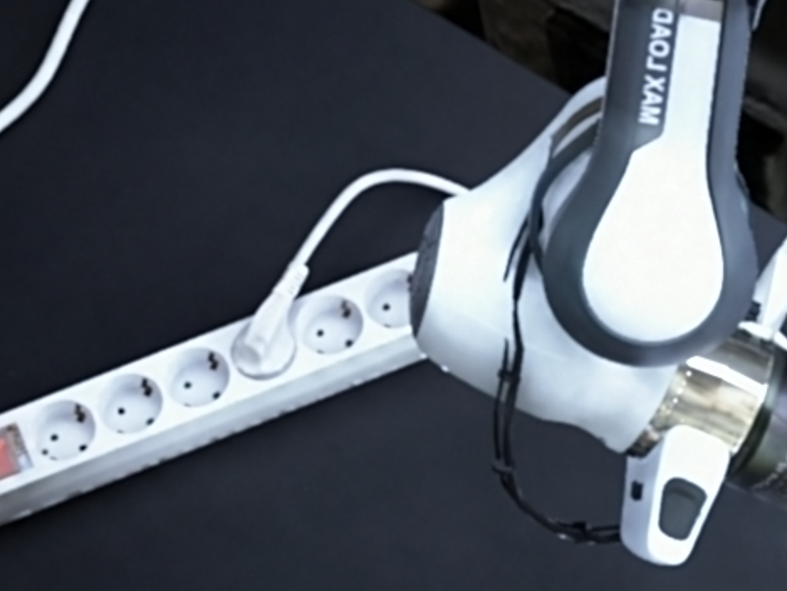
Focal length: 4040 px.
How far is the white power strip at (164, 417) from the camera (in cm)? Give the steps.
Actual size ~ 6.0 cm
Opposite edges: (142, 359), (179, 453)
Size in the image = sqrt((179 - 142)**2 + (453 - 359)**2) = 101 px
Distance from the camera = focal length * actual size / size in the image = 4040 * 6.0 / 101 = 240.0 cm
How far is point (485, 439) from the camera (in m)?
2.38
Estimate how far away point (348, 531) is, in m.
2.36
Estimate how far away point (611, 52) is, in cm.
185.1
